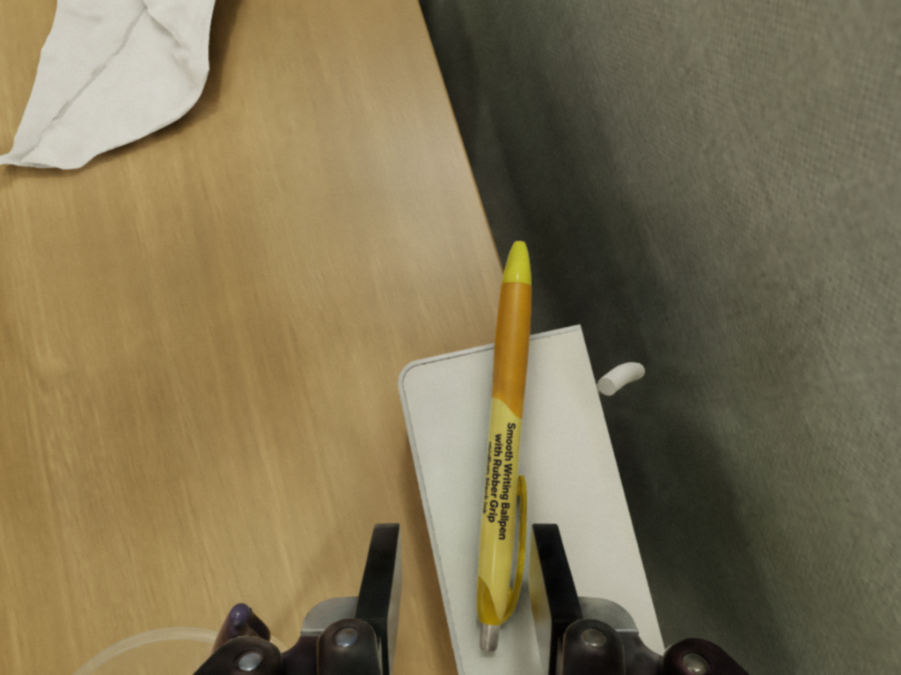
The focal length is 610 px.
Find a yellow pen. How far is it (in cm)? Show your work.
Location: (499, 488)
Edges: (495, 650), (522, 241)
Apparent size = sqrt((522 - 495)^2 + (650 - 241)^2) = 410 px
Real size: about 13.7 cm
Depth = focal length * real size / apparent size = 610 * 13.7 / 410 = 20.4 cm
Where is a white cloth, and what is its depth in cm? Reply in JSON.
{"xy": [96, 47], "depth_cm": 32.4}
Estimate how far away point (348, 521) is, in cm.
29.0
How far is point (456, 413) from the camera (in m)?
0.216
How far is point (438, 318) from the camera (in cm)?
30.6
